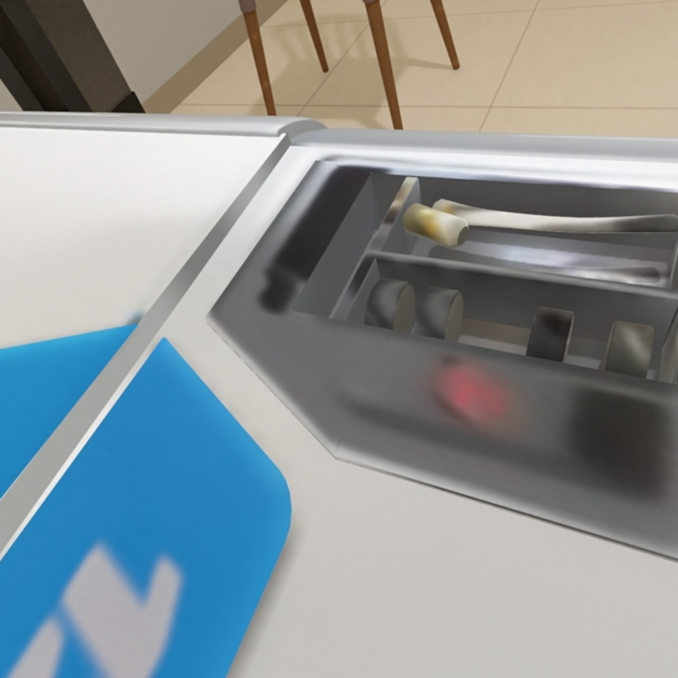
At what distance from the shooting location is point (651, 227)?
136 mm

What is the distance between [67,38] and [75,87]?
0.054m

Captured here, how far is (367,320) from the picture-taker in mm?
139

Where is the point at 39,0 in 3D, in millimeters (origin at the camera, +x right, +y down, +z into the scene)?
(-345, -389, 617)

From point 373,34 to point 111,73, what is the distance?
83.0cm

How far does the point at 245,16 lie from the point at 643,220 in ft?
5.176

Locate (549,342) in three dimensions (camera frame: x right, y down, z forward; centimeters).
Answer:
(4.7, 0.1, 12.0)

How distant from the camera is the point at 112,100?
2.393 ft

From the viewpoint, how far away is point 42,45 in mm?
647

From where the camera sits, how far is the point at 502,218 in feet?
0.493

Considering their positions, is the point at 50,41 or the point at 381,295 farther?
the point at 50,41

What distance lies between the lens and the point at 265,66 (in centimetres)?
154.1

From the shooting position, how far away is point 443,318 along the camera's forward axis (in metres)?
0.130

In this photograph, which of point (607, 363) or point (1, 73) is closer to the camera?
point (607, 363)

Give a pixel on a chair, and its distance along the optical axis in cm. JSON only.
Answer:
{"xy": [382, 55], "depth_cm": 136.2}

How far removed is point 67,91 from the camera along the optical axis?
693 mm

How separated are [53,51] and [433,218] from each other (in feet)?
2.284

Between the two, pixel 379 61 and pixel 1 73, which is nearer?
pixel 1 73
